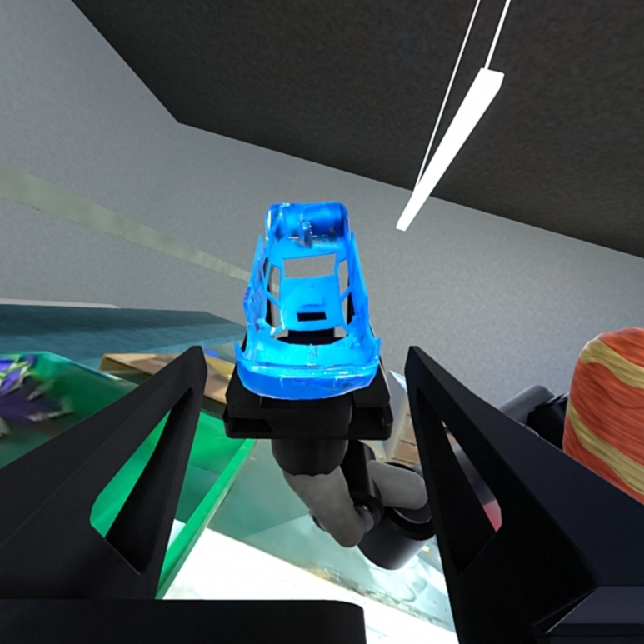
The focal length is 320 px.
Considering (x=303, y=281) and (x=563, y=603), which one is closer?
(x=563, y=603)

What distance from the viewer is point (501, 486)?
2.66 inches

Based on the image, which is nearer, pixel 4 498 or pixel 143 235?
pixel 4 498

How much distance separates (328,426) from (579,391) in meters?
0.130

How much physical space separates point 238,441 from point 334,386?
0.559m

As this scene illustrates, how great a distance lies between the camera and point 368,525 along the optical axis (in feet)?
0.857

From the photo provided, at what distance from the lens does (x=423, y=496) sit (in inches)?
10.89

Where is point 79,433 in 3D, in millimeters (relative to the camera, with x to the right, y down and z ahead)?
(-52, 23, 72)

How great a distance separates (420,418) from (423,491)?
0.202 meters

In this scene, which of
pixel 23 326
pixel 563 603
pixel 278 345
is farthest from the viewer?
pixel 23 326

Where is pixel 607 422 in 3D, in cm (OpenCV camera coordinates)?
(12.6, 4.3, 15.1)

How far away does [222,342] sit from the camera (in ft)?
6.052

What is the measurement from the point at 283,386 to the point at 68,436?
0.173 ft

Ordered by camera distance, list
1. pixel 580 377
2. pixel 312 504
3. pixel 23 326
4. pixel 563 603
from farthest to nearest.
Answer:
pixel 23 326 > pixel 312 504 > pixel 580 377 > pixel 563 603

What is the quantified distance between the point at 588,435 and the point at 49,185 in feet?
1.589

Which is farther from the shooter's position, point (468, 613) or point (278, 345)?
point (278, 345)

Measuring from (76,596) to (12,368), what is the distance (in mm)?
704

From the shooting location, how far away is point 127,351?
103.3 centimetres

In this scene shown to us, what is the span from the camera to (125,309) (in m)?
1.635

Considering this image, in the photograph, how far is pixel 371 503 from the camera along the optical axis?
0.830 feet

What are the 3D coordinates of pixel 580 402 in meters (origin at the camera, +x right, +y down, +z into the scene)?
(0.126, 0.038, 0.166)

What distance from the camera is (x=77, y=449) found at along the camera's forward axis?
6.7 cm

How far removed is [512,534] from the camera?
0.214 ft
